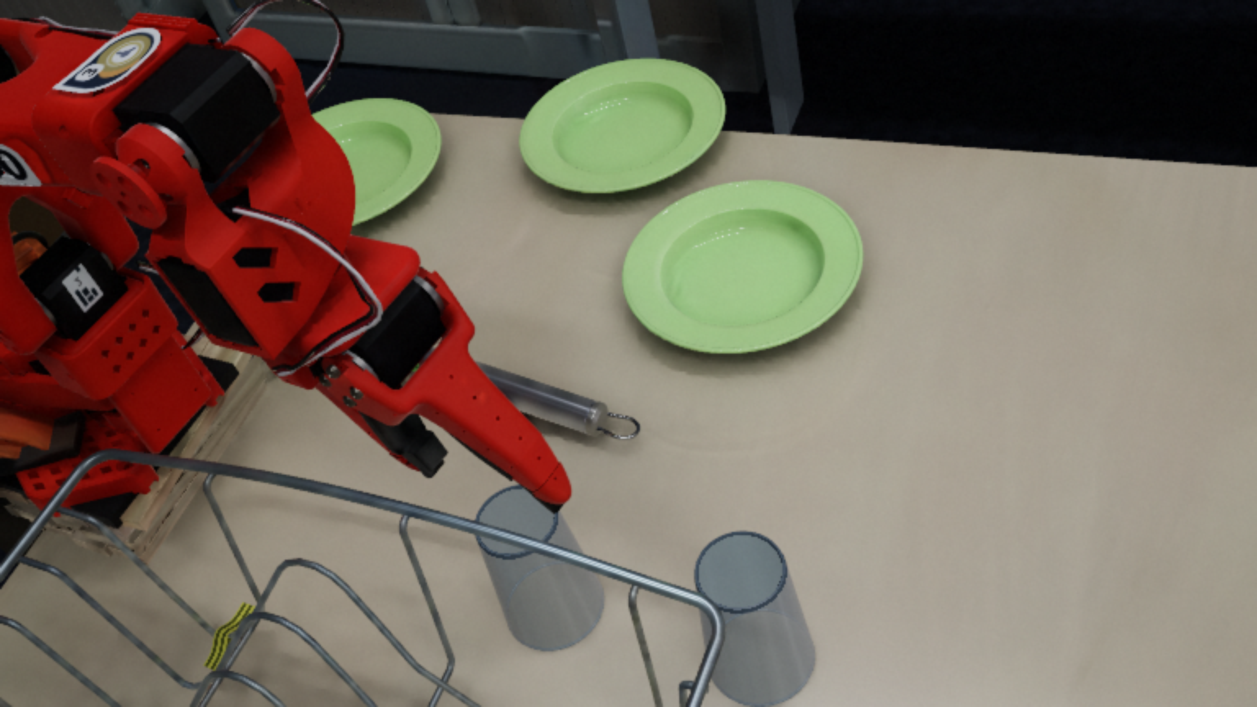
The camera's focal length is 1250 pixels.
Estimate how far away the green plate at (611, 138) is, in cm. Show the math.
True span: about 12.7 cm
Edges: (520, 151), (724, 100)
Apparent span = sqrt((724 - 520)^2 + (151 - 100)^2) = 210 px
Distance = focal length * true span / apparent span = 1250 * 12.7 / 210 = 75.6 cm
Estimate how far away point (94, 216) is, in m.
0.52
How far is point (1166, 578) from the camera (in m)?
0.51
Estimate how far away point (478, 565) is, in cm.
58.3
